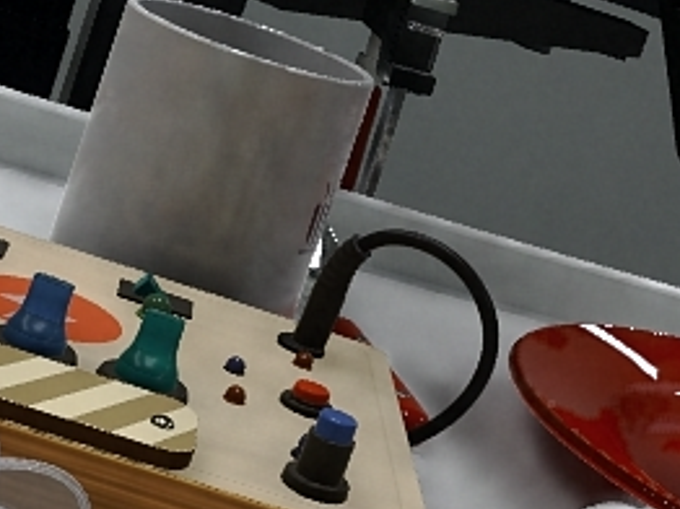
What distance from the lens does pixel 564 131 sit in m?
2.226

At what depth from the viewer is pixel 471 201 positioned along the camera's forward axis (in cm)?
223.5

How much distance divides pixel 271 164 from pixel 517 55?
65.99 inches

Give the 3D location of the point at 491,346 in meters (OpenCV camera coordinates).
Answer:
(0.040, 0.024, 0.492)

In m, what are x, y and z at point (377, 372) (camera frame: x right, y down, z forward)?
(0.010, 0.033, 0.516)

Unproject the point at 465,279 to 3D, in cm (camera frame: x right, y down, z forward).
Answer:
(3.3, 0.6, 49.0)

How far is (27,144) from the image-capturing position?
0.712 metres

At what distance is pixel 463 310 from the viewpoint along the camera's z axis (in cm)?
74.9

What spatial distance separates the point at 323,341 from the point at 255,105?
2.95 inches

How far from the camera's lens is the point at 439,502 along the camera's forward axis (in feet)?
1.710

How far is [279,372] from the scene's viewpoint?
486mm

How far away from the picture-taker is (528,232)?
2257mm

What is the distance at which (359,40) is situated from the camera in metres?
2.155

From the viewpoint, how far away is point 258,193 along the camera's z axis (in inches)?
21.44
